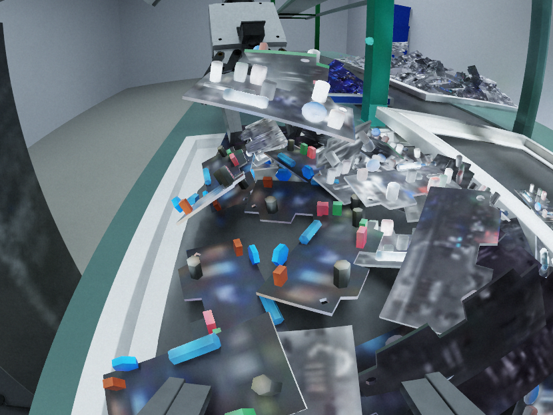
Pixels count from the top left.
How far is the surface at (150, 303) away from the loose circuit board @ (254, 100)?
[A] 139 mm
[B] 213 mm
[A]
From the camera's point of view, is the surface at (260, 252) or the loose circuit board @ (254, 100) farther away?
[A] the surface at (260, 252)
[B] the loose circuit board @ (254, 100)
[A]
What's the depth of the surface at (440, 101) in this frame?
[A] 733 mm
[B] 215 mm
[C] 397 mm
[A]
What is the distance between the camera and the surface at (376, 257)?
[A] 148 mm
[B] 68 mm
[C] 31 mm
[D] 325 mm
[A]
